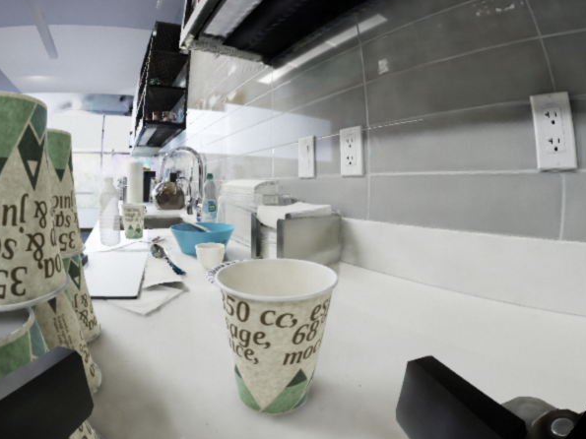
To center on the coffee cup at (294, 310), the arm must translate right.
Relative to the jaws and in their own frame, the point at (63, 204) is 0.168 metres left, 0.055 metres up and 0.129 metres forward.
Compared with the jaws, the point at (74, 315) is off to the left.
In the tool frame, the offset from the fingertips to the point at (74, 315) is 0.149 metres left, 0.039 metres down and 0.115 metres forward.
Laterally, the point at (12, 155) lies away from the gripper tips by 0.123 metres left.
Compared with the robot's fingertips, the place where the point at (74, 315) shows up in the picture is higher.
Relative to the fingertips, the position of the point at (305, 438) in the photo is lower.
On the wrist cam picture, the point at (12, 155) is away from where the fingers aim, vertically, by 0.076 metres up.
